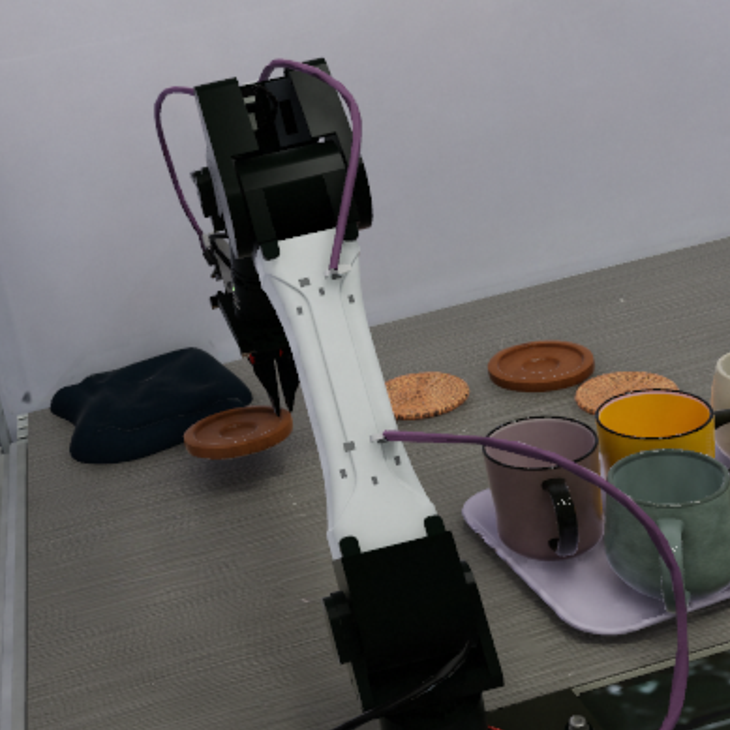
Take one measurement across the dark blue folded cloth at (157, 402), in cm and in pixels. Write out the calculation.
Physical span ~ 19.6 cm
Edges: (73, 430), (236, 376)
Span in the image = sqrt((236 - 73)**2 + (430 - 376)**2) = 172 px
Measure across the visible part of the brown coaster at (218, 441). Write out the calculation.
Physical span ~ 10.6 cm
Edges: (185, 445), (292, 419)
Span in the image = sqrt((292 - 185)**2 + (445 - 419)**2) = 110 px
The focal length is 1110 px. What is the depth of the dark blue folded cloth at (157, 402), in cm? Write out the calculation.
Distance from the camera = focal length * physical span / span in the image = 1110 * 19.6 / 172 = 126.5 cm
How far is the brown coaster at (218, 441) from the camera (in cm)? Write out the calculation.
Distance from the camera = focal length * physical span / span in the image = 1110 * 10.6 / 110 = 107.0 cm
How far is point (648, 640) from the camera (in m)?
0.756
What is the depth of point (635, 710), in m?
0.699
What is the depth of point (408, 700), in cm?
61.6
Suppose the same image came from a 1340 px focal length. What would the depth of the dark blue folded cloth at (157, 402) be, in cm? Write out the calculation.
Distance from the camera = focal length * physical span / span in the image = 1340 * 19.6 / 172 = 152.7 cm
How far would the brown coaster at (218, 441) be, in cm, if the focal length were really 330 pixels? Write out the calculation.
Distance from the camera = focal length * physical span / span in the image = 330 * 10.6 / 110 = 31.8 cm
